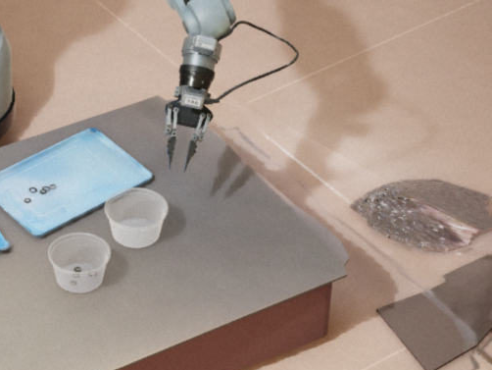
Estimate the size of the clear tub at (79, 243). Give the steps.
True size ≈ 12.0 cm
Opposite edges: (72, 232), (91, 290)
Apparent size = √((91 − 72)² + (290 − 232)²) = 61 px
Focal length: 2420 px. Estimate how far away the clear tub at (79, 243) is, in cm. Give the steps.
Depth = focal length × true size ÷ apparent size = 2420 × 12.0 ÷ 61 = 476.1 cm
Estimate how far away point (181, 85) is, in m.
4.586
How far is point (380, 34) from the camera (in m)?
5.465
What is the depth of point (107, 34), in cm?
545.7
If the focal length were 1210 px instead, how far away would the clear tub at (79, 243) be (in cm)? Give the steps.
Depth = focal length × true size ÷ apparent size = 1210 × 12.0 ÷ 61 = 238.0 cm
